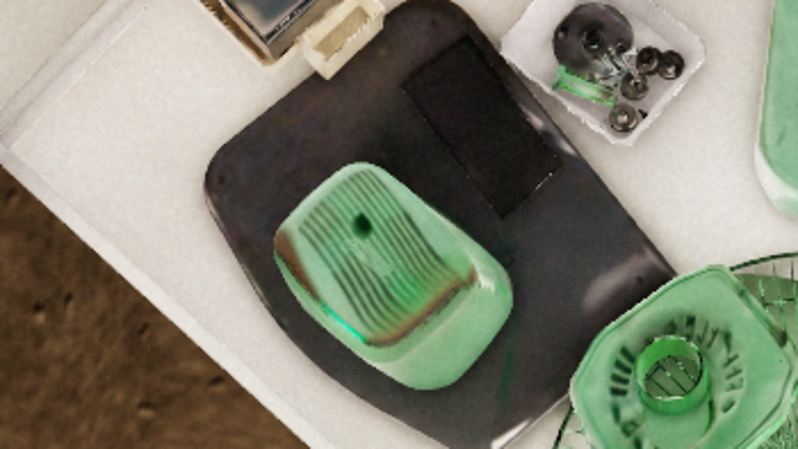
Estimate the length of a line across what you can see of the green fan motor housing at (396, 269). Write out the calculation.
Physical size ≈ 9.3 cm
Edges: (339, 341), (439, 216)
Size in pixels = √((439 - 339)² + (341 - 216)²) = 160 px
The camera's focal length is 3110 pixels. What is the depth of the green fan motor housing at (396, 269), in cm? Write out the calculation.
Depth = focal length · physical size / size in pixels = 3110 · 9.3 / 160 = 180.8 cm
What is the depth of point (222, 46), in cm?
199.5
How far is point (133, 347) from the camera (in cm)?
265.1
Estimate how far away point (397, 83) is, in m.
1.970
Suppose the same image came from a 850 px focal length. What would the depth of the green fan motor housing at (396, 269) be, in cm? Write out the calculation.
Depth = focal length · physical size / size in pixels = 850 · 9.3 / 160 = 49.4 cm
